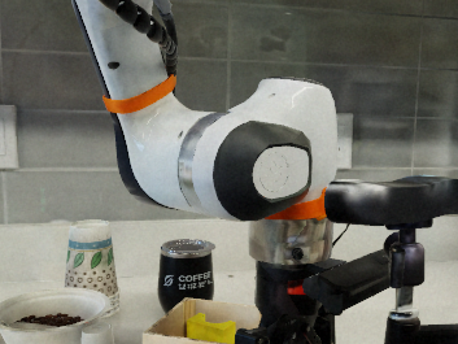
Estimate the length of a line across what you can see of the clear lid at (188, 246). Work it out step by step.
Physical size ≈ 8.1 cm
Endpoints: (162, 246), (215, 246)
Apparent size = 215 - 162 = 53 px
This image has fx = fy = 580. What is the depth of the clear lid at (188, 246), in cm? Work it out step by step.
Depth = focal length * physical size / apparent size = 580 * 8.1 / 53 = 88.6 cm
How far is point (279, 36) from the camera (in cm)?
112.0
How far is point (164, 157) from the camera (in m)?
0.510
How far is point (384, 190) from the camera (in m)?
0.392
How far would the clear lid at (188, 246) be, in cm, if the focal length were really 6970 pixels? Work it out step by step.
Depth = focal length * physical size / apparent size = 6970 * 8.1 / 53 = 1065.2 cm
